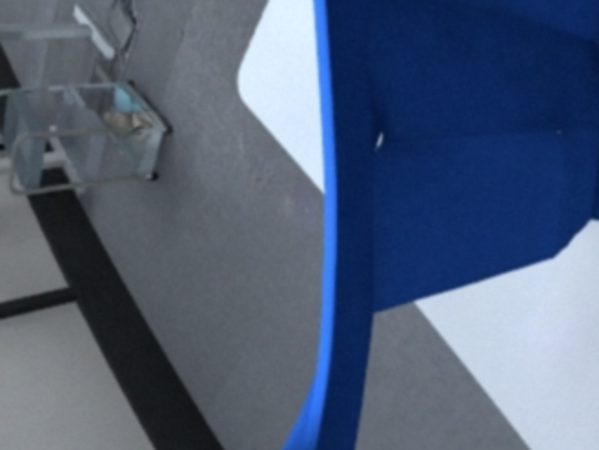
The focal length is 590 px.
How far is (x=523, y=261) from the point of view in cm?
31.6

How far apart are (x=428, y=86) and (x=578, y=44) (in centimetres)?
23.0

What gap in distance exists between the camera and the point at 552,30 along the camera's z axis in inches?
14.49

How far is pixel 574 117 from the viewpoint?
36.4cm

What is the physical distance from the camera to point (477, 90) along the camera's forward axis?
0.911ft

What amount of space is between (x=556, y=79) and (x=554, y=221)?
97 millimetres

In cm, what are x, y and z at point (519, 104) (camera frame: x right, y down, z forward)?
(12.0, -6.7, 30.5)

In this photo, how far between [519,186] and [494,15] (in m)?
0.10

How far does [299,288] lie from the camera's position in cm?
199.4

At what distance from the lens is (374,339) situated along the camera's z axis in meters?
1.77

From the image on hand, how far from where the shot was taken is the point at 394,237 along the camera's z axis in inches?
9.93

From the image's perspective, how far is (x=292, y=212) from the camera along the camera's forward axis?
1.97 m

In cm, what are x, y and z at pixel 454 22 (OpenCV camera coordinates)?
(7.7, -10.2, 27.9)

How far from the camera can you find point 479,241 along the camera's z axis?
0.945 ft

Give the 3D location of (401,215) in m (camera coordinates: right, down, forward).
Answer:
(0.044, -0.004, 0.252)
